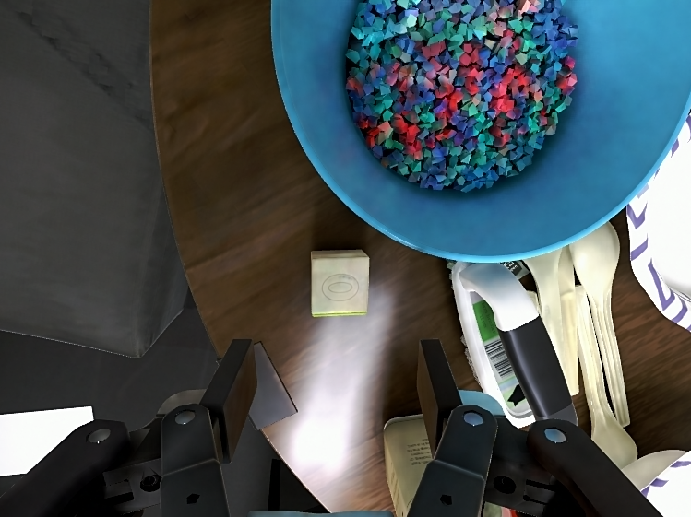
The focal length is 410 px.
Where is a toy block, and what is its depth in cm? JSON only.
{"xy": [336, 285], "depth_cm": 20.8}
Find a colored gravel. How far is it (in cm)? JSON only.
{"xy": [492, 101], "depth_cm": 20.8}
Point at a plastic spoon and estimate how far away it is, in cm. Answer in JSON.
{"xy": [600, 254], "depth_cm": 23.4}
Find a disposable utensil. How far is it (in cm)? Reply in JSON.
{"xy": [613, 436], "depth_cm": 26.7}
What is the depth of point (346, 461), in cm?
25.9
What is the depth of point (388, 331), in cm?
24.6
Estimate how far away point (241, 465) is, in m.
1.37
